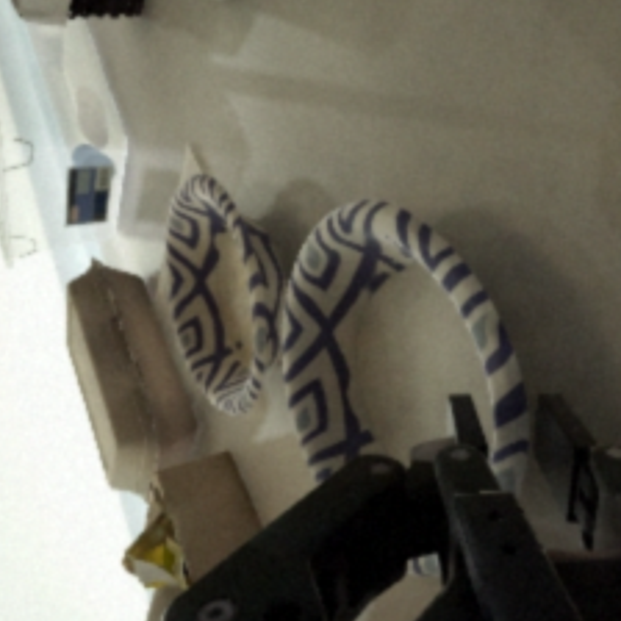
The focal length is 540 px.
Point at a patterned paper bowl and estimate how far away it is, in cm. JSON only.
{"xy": [242, 281], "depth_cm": 37.5}
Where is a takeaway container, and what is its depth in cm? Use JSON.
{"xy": [153, 406], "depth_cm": 48.5}
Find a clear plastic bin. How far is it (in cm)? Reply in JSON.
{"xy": [51, 92], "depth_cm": 51.2}
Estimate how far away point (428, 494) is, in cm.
11.8
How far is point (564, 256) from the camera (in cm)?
17.7
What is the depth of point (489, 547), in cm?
8.5
